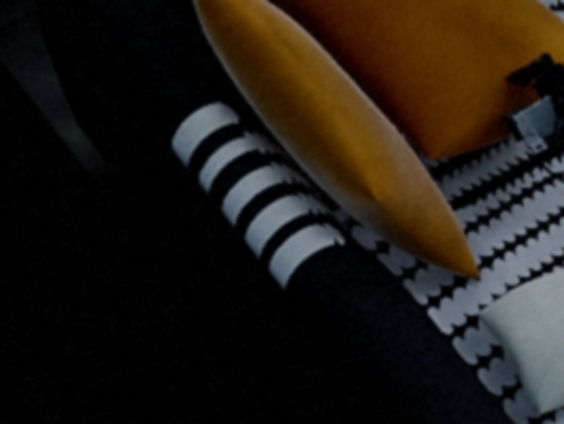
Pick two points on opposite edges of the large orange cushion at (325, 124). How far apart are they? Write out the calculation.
Real size ≈ 14.3 cm
Edges: (291, 155), (362, 91)
Size in pixels = sqrt((362 - 291)^2 + (155 - 91)^2) = 96 px
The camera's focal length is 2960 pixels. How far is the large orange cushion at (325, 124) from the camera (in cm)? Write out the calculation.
Distance from the camera = focal length * real size / size in pixels = 2960 * 14.3 / 96 = 440.9 cm
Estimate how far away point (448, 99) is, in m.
4.544
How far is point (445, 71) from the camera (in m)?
4.566
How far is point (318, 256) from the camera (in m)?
4.280
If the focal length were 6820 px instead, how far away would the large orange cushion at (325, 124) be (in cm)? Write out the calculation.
Distance from the camera = focal length * real size / size in pixels = 6820 * 14.3 / 96 = 1015.9 cm
